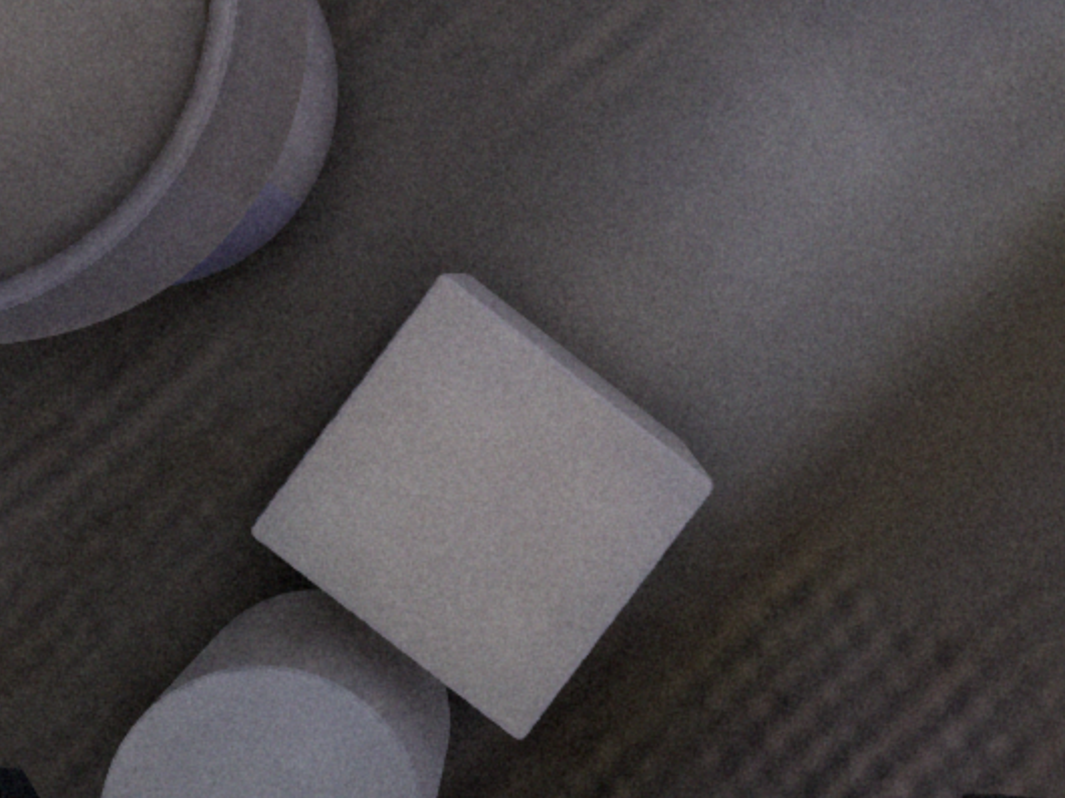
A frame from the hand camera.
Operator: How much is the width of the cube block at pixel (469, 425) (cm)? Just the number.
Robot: 3.0
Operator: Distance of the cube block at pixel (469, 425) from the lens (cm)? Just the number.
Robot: 11.9
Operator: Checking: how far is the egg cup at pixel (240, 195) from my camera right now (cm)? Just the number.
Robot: 10.2
